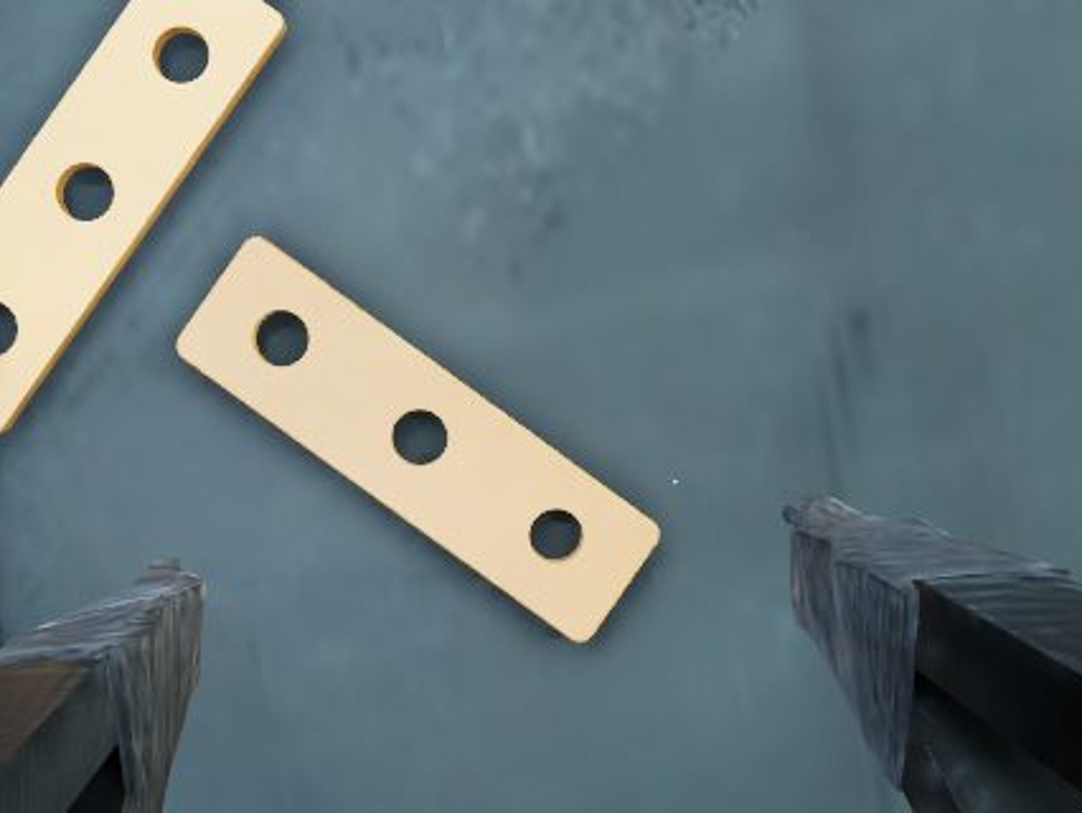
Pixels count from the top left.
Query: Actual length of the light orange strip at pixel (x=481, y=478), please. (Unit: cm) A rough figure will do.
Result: 11
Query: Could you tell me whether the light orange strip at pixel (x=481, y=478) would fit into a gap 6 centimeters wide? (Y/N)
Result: Y
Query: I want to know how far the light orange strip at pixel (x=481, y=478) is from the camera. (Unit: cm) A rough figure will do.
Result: 28
